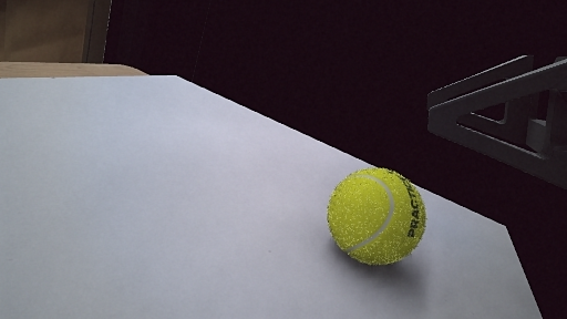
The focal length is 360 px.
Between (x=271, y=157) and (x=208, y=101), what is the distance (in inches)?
6.41

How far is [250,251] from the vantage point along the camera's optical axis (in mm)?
224

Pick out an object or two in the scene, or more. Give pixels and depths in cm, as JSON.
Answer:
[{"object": "yellow tennis ball", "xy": [385, 213], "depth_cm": 22.1}]

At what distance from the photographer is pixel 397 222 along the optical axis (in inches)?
8.67

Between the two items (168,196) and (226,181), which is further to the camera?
(226,181)

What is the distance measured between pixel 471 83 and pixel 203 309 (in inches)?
10.07

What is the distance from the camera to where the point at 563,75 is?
0.175 m

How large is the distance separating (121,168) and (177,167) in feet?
0.143

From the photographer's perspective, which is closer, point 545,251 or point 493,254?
point 493,254

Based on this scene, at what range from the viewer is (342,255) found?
0.834 ft

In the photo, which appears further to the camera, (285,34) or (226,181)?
(285,34)

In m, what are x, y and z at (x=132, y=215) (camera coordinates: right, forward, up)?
(-0.092, 0.219, -0.034)

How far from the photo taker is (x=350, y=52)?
1.248m

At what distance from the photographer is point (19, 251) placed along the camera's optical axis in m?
0.168

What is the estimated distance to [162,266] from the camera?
0.621 ft

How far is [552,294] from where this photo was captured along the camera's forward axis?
45.79 inches

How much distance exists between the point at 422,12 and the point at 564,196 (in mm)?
769

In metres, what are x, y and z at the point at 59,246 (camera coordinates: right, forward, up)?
(-0.111, 0.179, -0.043)
